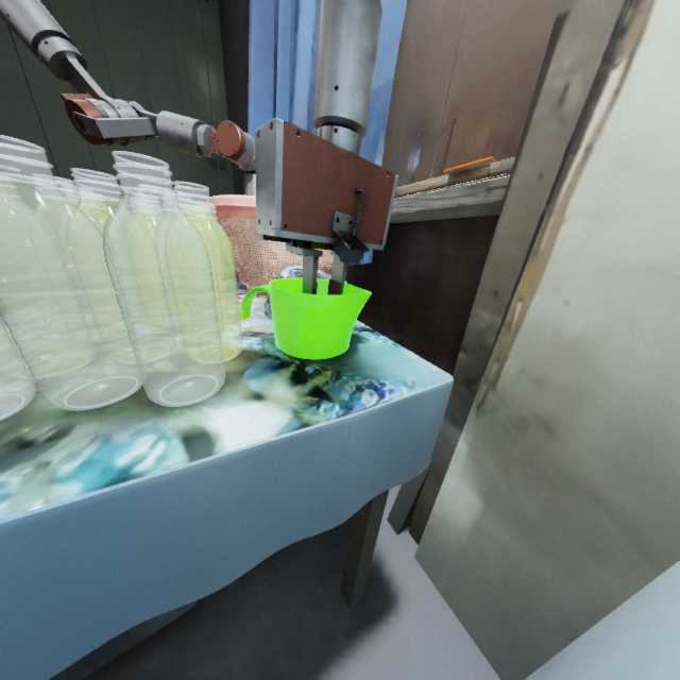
(1) Note to self: check how much farther the spot at (564, 343) is from the camera than the table at (84, 590). Measure in cm. Number only.
Solution: 14.5
(2) How far back from the lens is the green jug at (323, 328)? Measure in cm. Number only.
Solution: 26.7
(3) The spot at (378, 96) is it farther from camera than the standing clear bottle at (173, 358)? Write 1 for yes and 0 for no.
Solution: 1
(4) camera to the spot at (390, 64) distance pls
Measure in cm. Number only.
Solution: 47.4
(5) Give the depth of the spot at (494, 521) relative to the camera. Measure in cm. Number only.
Solution: 40.1
(6) camera to the spot at (431, 525) longer than camera to the spot at (559, 176)? Write 1 for yes and 0 for no.
Solution: 1
(7) Depth estimate for the spot at (387, 77), please. Measure in cm. Number only.
Solution: 48.4
